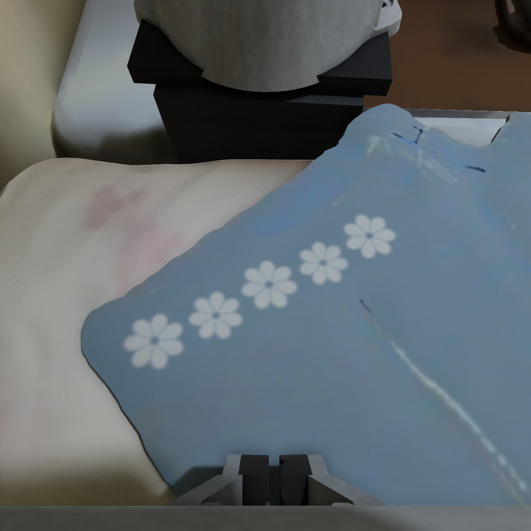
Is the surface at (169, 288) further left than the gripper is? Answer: Yes.
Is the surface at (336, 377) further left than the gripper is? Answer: No.
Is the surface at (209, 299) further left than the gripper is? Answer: Yes.
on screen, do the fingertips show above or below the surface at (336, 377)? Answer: Below.
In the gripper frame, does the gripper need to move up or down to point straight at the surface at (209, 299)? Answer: Up.
